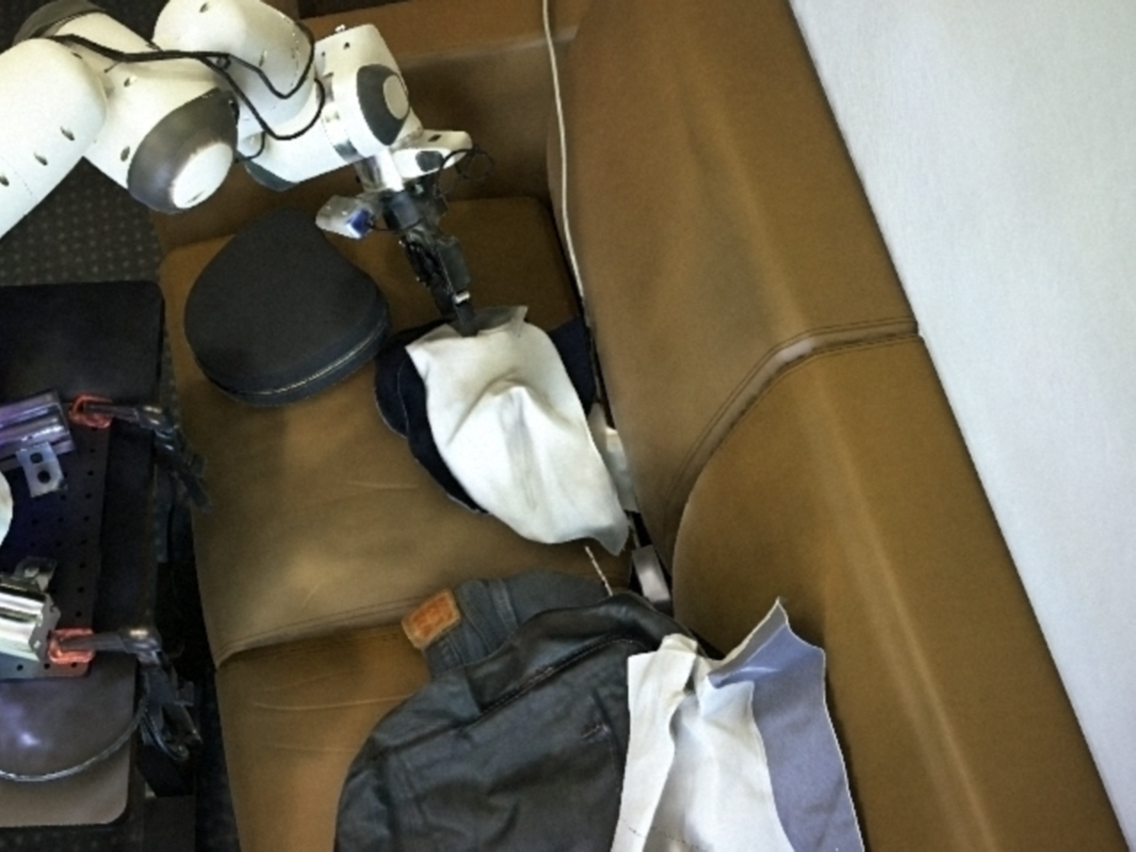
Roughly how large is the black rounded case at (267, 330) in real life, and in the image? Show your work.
Physical span ~ 21.8 cm
Endpoints: (214, 384), (343, 255)
Span in pixels = sqrt((343 - 214)**2 + (384 - 255)**2) = 182 px
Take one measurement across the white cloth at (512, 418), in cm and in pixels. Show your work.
Physical span ~ 30.4 cm
Endpoints: (449, 323), (591, 537)
Span in pixels = sqrt((591 - 449)**2 + (537 - 323)**2) = 257 px
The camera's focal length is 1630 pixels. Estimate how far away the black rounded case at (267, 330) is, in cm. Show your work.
Depth = focal length * physical span / span in pixels = 1630 * 21.8 / 182 = 195.2 cm
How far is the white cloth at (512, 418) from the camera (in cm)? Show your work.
Depth = focal length * physical span / span in pixels = 1630 * 30.4 / 257 = 192.8 cm
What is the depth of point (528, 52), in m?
1.974
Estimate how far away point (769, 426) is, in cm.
154.3
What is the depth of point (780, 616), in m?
1.390
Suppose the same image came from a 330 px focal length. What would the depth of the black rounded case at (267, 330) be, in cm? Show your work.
Depth = focal length * physical span / span in pixels = 330 * 21.8 / 182 = 39.5 cm
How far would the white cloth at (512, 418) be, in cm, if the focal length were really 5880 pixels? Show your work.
Depth = focal length * physical span / span in pixels = 5880 * 30.4 / 257 = 695.5 cm
